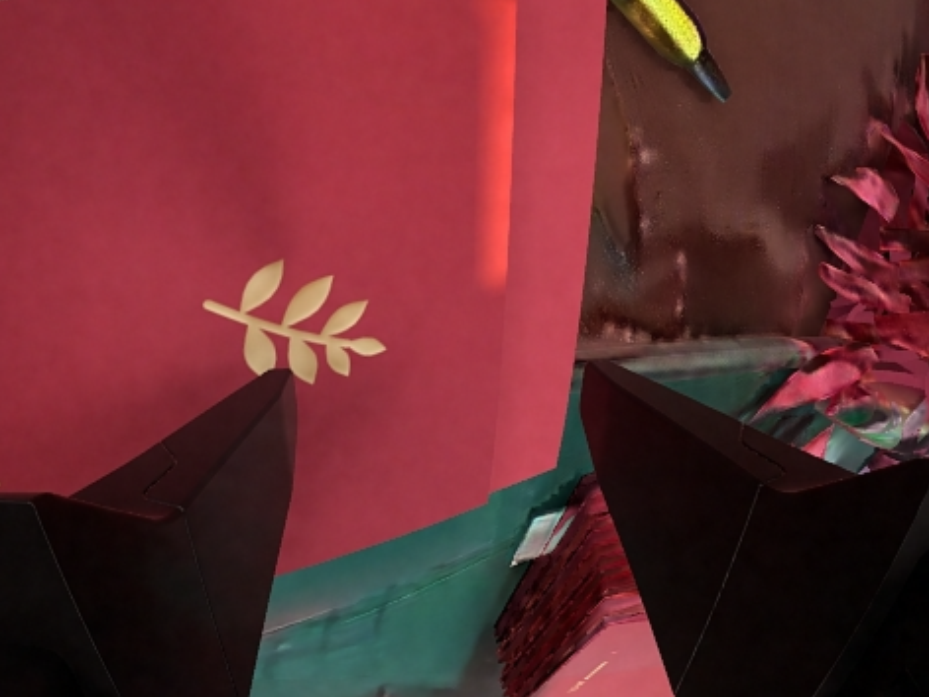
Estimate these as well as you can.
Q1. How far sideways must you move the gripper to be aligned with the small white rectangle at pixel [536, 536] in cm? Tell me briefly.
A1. Roughly 7.0 cm to the right.

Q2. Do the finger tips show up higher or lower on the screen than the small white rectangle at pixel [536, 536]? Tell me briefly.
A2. In the picture, the finger tips appear higher than the small white rectangle at pixel [536, 536].

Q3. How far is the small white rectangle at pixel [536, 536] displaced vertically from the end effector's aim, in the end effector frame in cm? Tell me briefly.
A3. Estimate: 15.9 cm down.

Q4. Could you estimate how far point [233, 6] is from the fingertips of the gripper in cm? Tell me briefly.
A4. roughly 7.5 cm

